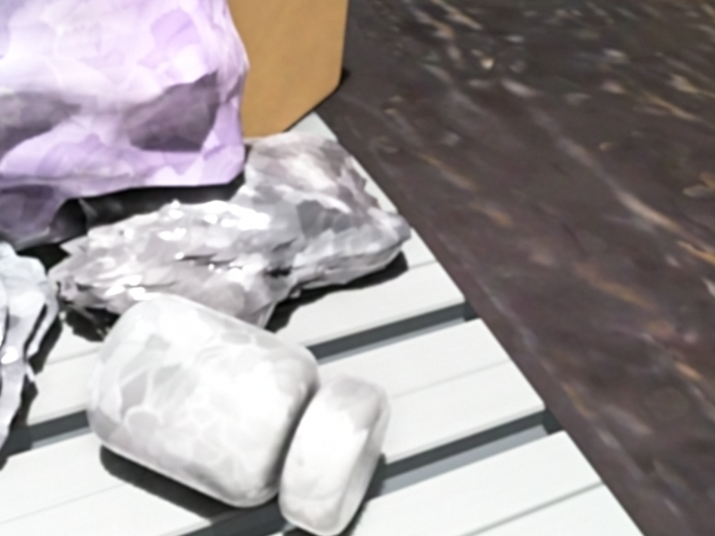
Prompt: The length of the small bottle is what? Tell me briefly.
Response: Probably 6.8 cm.

Prompt: Let's figure out how wide the small bottle is. Tell me briefly.
Response: Roughly 3.8 cm.

